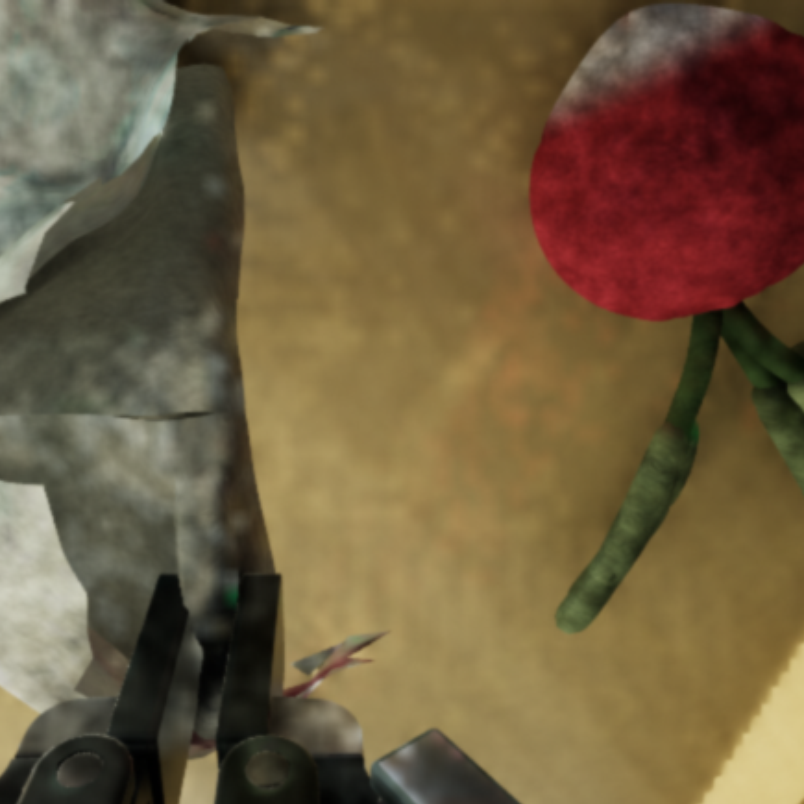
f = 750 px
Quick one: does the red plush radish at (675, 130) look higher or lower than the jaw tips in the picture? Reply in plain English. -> The red plush radish at (675, 130) is higher in the picture.
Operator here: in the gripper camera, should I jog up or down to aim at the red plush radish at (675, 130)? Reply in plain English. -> Up, in the image.
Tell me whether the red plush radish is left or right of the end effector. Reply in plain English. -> right
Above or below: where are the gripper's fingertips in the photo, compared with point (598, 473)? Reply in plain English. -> In the photo, the gripper's fingertips are below point (598, 473).
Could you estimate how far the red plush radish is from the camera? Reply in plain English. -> About 158 millimeters from the camera.
